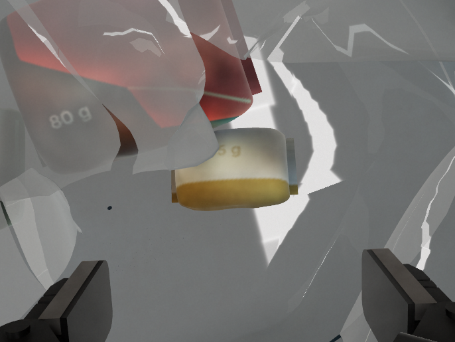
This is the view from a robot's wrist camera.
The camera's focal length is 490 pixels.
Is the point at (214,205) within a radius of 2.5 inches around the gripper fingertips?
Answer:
No
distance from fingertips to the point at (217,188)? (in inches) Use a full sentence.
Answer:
Measured at the fingertips, my distance to the point at (217,188) is 2.7 inches.
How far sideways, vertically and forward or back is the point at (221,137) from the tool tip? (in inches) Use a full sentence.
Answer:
The displacement from the fingertips to the point at (221,137) in the end-effector frame is 0.2 inches left, 1.3 inches up and 2.9 inches forward.
